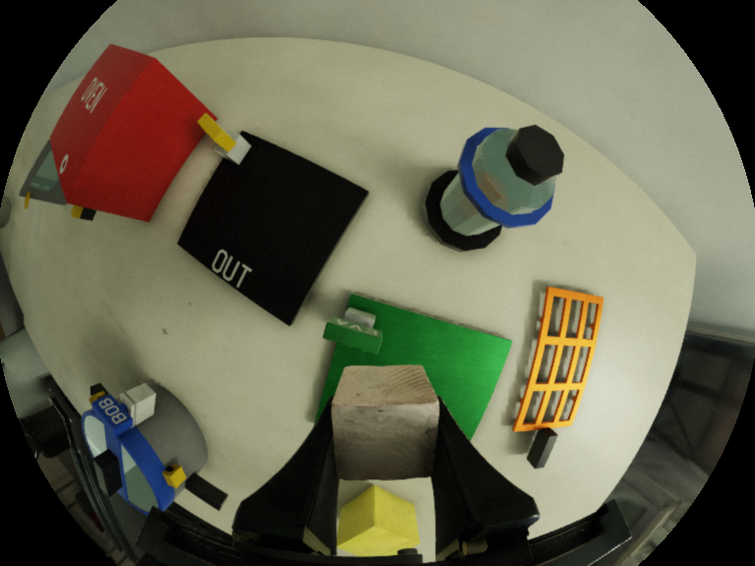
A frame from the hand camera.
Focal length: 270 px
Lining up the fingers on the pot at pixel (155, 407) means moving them 24 cm to the left and 10 cm down.
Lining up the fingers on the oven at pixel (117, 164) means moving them 24 cm to the left and 14 cm up.
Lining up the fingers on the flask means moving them 5 cm to the right and 10 cm up.
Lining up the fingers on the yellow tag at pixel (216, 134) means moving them 13 cm to the left and 14 cm up.
